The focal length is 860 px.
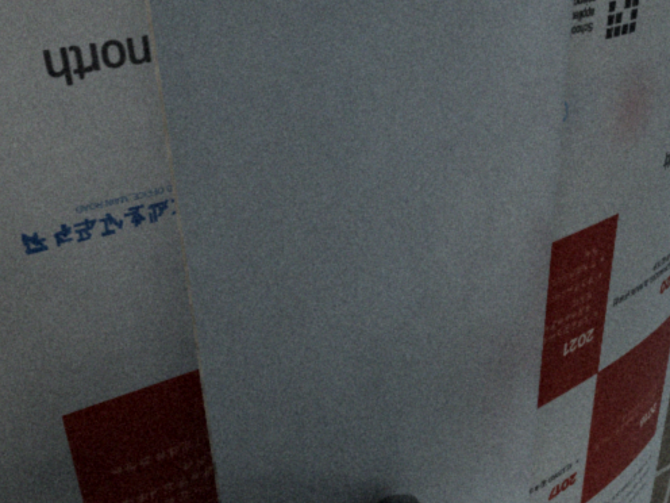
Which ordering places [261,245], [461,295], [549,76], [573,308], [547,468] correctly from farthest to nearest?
[547,468]
[573,308]
[549,76]
[461,295]
[261,245]

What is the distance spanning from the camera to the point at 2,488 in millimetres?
144

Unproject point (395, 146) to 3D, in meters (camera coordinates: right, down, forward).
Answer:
(0.007, -0.013, 0.105)

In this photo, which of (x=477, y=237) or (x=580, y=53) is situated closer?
(x=477, y=237)

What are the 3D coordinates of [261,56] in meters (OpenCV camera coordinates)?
(-0.006, -0.017, 0.075)

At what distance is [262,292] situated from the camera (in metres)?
0.08

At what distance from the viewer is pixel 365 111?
0.313 ft

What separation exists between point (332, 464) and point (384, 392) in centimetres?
1.5

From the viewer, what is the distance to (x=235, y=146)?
7.4 cm

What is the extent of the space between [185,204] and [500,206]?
0.310 feet

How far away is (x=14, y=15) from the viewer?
11.9 centimetres

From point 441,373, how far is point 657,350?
0.14 m

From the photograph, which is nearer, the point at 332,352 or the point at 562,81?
the point at 332,352

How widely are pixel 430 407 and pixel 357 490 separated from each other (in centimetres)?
2.7

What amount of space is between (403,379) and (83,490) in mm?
67

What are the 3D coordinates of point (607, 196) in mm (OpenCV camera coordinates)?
(65, -13, 203)

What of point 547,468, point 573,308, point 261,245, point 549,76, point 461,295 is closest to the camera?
point 261,245

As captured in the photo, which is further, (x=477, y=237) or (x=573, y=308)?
(x=573, y=308)

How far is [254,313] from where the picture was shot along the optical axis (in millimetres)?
82

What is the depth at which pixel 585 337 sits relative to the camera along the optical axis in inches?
8.63

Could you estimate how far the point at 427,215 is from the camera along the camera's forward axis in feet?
0.39

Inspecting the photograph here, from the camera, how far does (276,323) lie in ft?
0.28

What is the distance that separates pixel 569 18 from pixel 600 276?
0.07 meters
